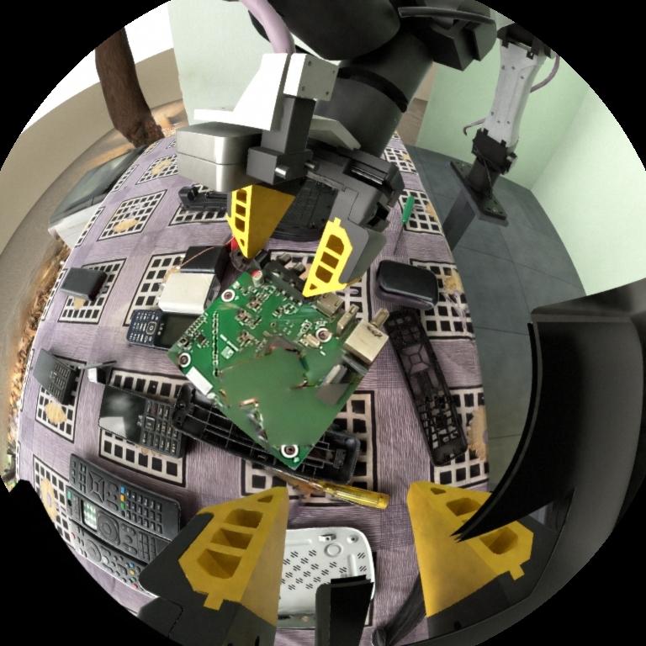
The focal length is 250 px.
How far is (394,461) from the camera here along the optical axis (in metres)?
0.218

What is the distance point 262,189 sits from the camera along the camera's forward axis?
14.8 centimetres

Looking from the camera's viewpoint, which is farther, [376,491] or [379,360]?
[379,360]

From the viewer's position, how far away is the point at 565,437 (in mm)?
10

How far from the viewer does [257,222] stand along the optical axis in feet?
0.547

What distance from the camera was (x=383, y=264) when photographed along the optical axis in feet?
0.949

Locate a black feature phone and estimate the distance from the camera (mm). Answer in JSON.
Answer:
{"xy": [134, 415], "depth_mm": 204}

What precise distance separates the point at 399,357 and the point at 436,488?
19.4 cm

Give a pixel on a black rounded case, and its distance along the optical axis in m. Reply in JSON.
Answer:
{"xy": [410, 285], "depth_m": 0.278}

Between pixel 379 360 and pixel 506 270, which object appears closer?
pixel 379 360

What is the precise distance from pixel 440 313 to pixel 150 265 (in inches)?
16.76

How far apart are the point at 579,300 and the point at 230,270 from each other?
337mm

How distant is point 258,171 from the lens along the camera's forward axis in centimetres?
7.5

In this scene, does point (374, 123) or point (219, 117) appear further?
point (374, 123)

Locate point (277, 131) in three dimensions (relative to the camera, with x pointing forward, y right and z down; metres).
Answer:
(0.065, -0.015, -0.065)

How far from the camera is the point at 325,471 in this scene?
0.210 metres

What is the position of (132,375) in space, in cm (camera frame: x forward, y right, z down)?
(23.9, -23.9, 6.6)

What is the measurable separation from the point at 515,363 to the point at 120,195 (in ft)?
5.631

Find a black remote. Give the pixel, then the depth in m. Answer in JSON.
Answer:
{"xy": [117, 500], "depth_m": 0.153}

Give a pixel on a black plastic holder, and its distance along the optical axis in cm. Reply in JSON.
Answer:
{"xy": [187, 194], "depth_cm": 32.6}

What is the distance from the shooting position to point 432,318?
28.9 centimetres
